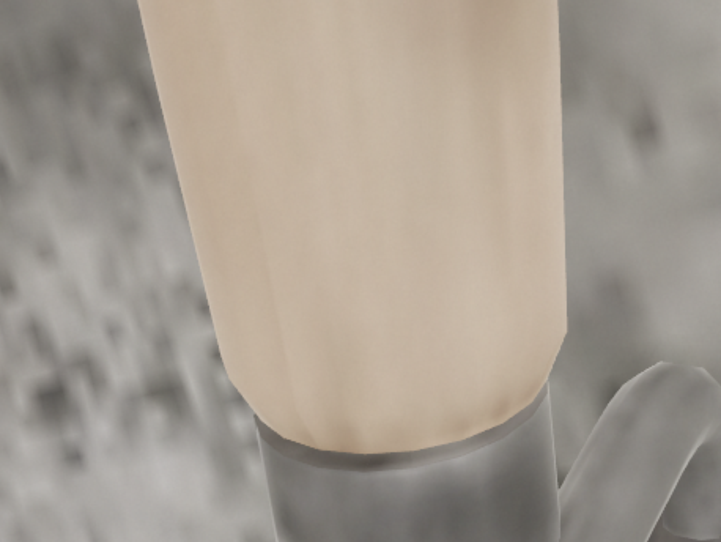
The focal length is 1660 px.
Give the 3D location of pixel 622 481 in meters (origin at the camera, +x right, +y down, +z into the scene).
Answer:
(0.025, 0.020, 0.156)

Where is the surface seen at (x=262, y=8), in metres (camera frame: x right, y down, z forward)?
(-0.006, -0.015, 0.099)

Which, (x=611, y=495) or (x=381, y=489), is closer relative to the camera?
(x=381, y=489)

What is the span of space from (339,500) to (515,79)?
0.105ft

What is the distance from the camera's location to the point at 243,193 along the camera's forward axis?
0.347ft

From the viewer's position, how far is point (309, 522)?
118 millimetres

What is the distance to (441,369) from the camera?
10.9cm

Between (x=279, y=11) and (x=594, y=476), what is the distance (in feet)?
0.239

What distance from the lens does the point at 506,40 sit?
0.338 ft

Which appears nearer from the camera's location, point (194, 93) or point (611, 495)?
point (194, 93)

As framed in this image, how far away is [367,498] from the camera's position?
11.4 cm

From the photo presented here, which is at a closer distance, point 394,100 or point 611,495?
point 394,100

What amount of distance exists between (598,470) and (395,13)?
71 millimetres

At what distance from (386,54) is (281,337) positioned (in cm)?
2.1

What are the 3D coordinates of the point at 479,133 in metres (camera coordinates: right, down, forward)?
(0.007, -0.009, 0.104)

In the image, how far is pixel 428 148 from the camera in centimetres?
10.2

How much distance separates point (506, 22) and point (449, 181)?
1.0 centimetres

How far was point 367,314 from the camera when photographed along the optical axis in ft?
0.350

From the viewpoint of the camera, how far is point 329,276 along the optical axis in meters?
0.106

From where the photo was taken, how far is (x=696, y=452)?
0.563 ft
